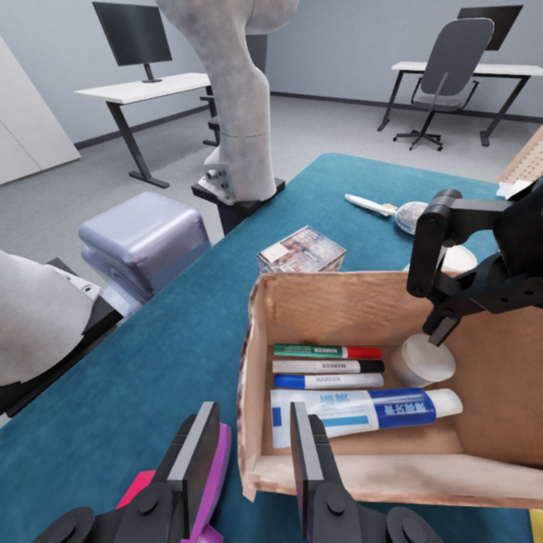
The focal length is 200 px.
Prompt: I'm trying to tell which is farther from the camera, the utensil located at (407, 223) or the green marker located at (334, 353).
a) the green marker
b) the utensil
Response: b) the utensil

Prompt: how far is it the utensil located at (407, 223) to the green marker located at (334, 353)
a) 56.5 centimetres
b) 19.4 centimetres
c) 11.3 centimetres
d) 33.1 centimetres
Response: d) 33.1 centimetres

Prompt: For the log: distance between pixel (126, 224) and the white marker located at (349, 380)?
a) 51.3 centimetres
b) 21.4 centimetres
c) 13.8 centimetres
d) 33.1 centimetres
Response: a) 51.3 centimetres

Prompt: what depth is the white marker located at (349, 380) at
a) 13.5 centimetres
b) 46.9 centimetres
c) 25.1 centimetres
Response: c) 25.1 centimetres

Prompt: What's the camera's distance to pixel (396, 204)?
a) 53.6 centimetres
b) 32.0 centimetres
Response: a) 53.6 centimetres

